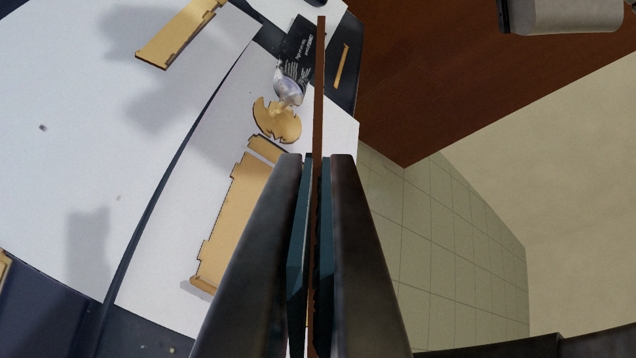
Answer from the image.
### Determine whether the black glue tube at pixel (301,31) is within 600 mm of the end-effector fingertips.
Yes

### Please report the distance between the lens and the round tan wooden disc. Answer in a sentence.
The camera sees the round tan wooden disc at a depth of 315 mm.

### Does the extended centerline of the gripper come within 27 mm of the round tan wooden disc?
No

